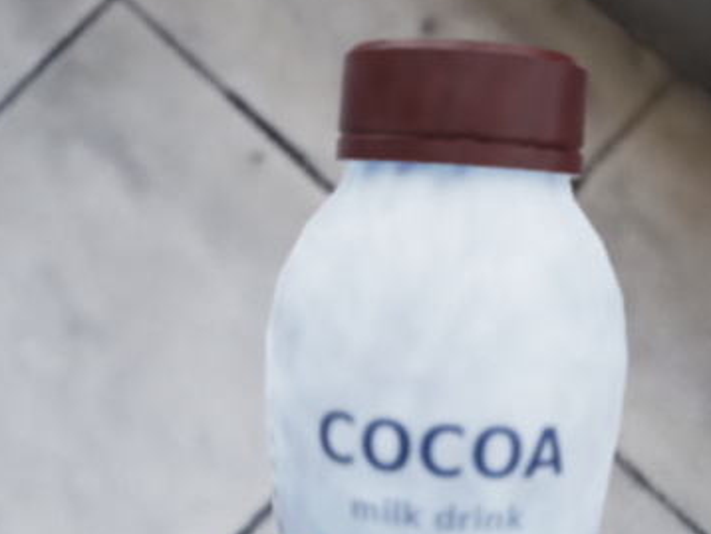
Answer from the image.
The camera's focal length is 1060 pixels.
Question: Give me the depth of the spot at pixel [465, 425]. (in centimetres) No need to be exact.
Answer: about 14 centimetres

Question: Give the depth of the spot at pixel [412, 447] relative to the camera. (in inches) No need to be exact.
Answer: about 5 inches

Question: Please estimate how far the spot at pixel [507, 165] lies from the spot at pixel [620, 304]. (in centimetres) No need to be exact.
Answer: about 3 centimetres

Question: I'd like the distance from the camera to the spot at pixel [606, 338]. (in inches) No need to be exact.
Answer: about 6 inches

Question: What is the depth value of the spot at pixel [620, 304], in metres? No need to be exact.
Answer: about 0.15 metres

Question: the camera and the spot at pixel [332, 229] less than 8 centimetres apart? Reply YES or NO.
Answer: NO

